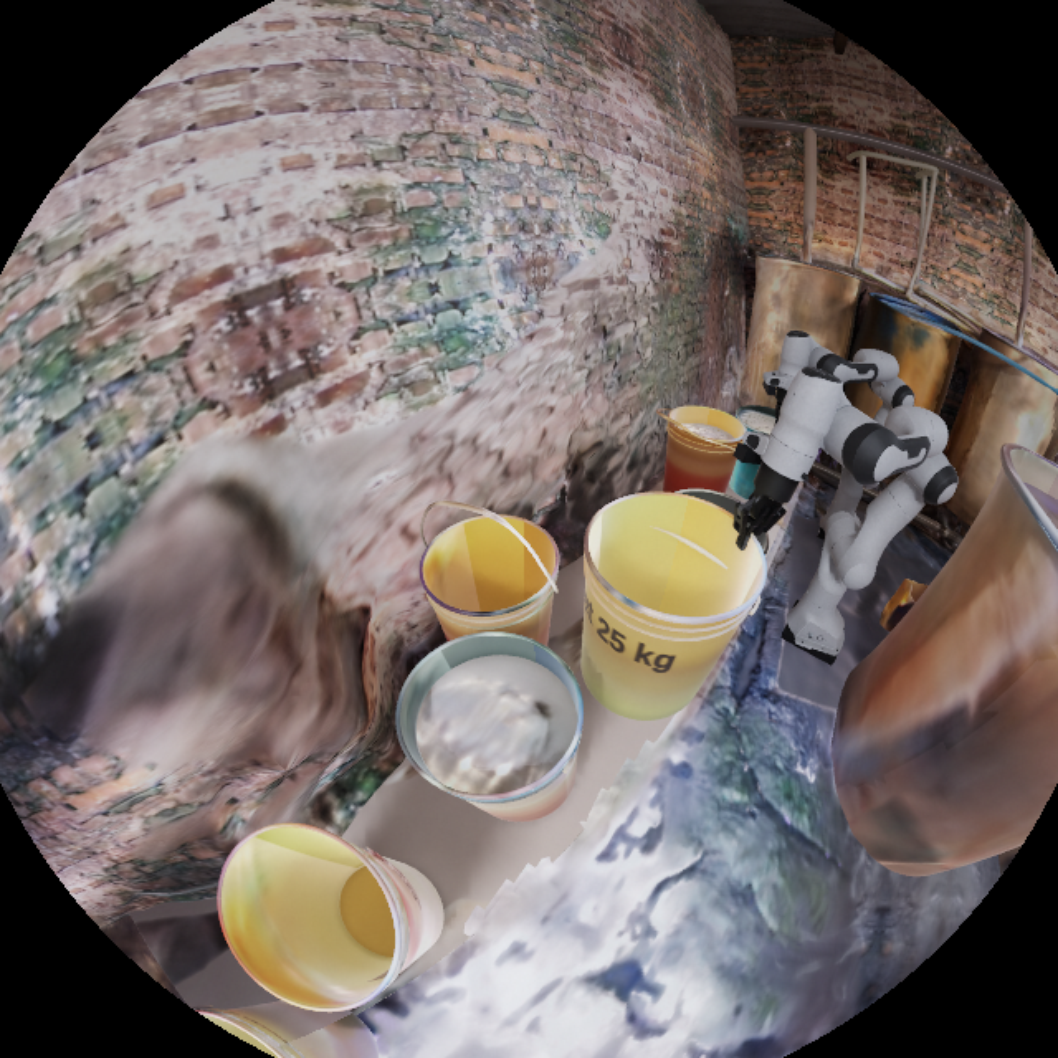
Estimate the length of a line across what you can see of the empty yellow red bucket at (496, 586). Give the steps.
True size: about 30.0 cm
Edge pixels: (420, 569), (556, 576)
Apparent size = sqrt((556 - 420)^2 + (576 - 569)^2) = 136 px
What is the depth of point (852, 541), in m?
0.799
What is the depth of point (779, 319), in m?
1.609
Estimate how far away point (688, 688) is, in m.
0.686
